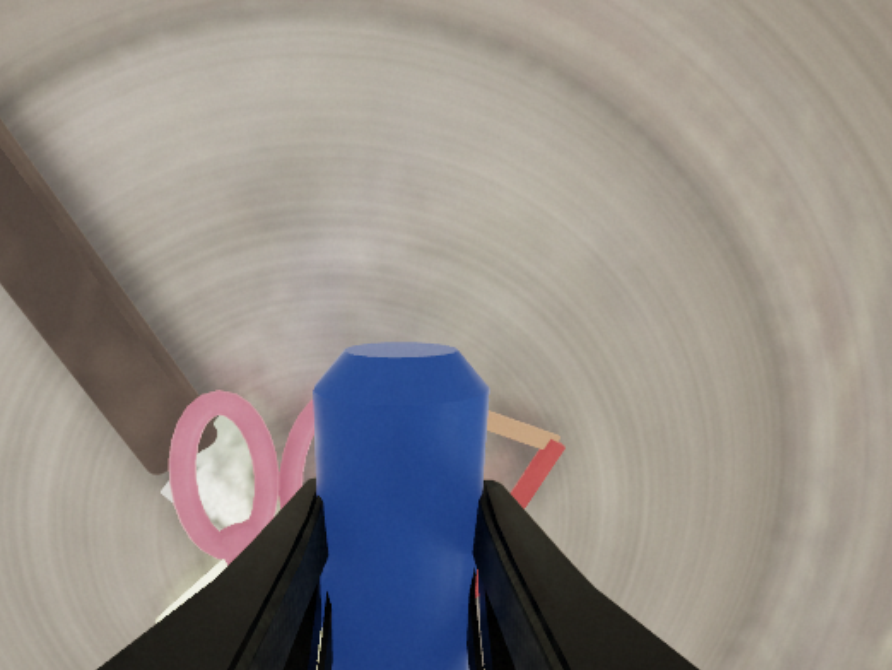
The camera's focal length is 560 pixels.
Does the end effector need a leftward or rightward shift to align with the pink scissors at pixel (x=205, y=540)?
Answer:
Left, as far as I can tell.
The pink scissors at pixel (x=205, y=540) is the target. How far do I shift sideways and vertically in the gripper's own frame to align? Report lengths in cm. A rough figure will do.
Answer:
You'd move 6 cm to the left and 6 cm down.
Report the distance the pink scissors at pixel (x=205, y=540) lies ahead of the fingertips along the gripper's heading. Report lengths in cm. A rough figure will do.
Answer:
The pink scissors at pixel (x=205, y=540): 5 cm.
